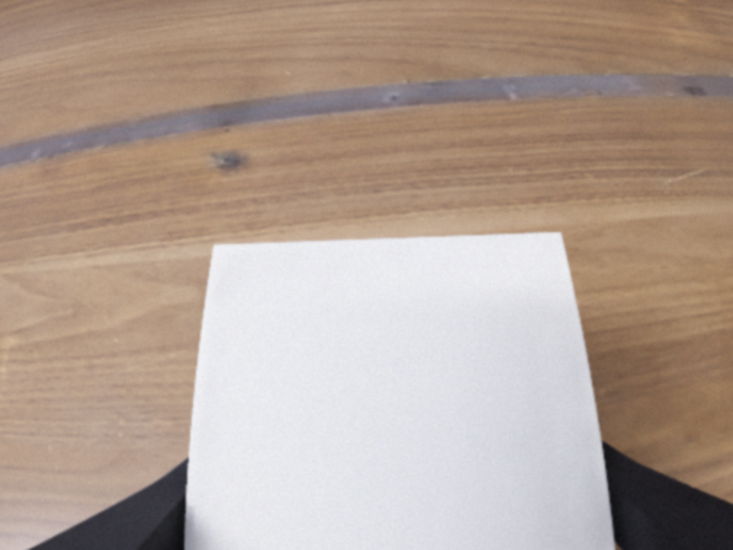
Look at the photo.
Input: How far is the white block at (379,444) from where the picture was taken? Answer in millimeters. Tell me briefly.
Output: Depth: 77 millimetres.
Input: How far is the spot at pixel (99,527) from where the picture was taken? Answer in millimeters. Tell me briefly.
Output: Depth: 62 millimetres.
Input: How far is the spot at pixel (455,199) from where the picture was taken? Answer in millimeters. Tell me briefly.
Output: Depth: 227 millimetres.
